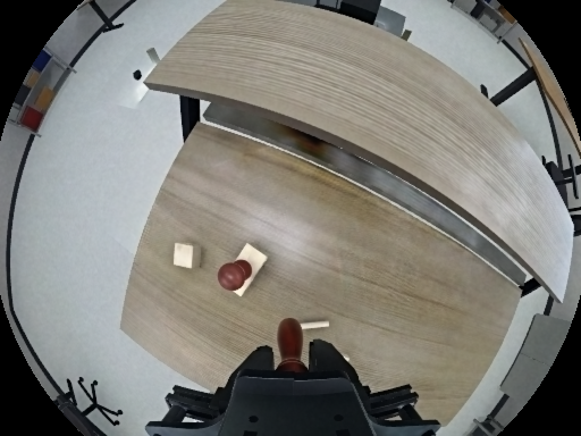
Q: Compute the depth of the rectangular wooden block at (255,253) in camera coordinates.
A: 9.3 inches
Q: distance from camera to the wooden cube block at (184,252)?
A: 9.4 inches
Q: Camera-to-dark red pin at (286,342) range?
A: 4.4 inches
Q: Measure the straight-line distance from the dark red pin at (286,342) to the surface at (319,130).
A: 5.8 inches
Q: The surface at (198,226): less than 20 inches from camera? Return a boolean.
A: True
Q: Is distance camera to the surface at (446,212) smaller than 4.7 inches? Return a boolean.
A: False
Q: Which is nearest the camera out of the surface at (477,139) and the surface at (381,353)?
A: The surface at (477,139)
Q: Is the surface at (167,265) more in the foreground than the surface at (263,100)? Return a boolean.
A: False
